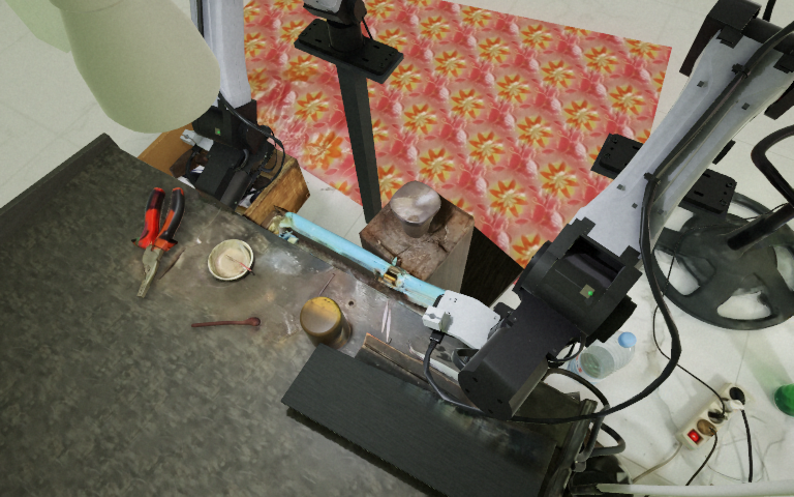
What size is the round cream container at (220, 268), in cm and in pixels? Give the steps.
Physical size ≈ 7.0 cm
Opposite edges: (214, 276), (247, 243)
Size in pixels = √((247 - 214)² + (276 - 243)²) = 47 px
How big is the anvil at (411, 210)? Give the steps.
Physical size ≈ 7.6 cm
Opposite edges: (400, 222), (433, 189)
Size in pixels = √((433 - 400)² + (222 - 189)²) = 47 px
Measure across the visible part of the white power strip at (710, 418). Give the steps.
Physical size ≈ 21.3 cm
Opposite edges: (683, 446), (740, 389)
Size in pixels = √((740 - 683)² + (446 - 389)²) = 81 px
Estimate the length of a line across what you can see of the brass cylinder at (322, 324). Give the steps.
Physical size ≈ 5.3 cm
Opposite edges: (306, 333), (343, 314)
Size in pixels = √((343 - 306)² + (333 - 314)²) = 42 px
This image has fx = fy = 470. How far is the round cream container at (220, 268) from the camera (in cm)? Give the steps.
Depth = focal length × physical size / size in pixels = 470 × 7.0 / 47 = 70.0 cm
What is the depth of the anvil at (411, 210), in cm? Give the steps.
Depth = focal length × physical size / size in pixels = 470 × 7.6 / 47 = 76.0 cm
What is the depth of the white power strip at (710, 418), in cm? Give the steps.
Depth = focal length × physical size / size in pixels = 470 × 21.3 / 81 = 123.6 cm
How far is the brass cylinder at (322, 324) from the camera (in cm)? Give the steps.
Depth = focal length × physical size / size in pixels = 470 × 5.3 / 42 = 59.3 cm
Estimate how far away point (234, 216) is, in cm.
77.5
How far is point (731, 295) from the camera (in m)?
1.35
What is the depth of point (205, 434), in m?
0.62
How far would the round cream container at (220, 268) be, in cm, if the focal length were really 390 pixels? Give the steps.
Depth = focal length × physical size / size in pixels = 390 × 7.0 / 47 = 58.1 cm
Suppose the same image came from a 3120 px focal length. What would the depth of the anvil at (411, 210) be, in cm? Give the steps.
Depth = focal length × physical size / size in pixels = 3120 × 7.6 / 47 = 504.5 cm
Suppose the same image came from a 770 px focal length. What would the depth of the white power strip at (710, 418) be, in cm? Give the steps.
Depth = focal length × physical size / size in pixels = 770 × 21.3 / 81 = 202.5 cm
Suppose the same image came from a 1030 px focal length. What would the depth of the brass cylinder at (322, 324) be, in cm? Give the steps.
Depth = focal length × physical size / size in pixels = 1030 × 5.3 / 42 = 130.0 cm
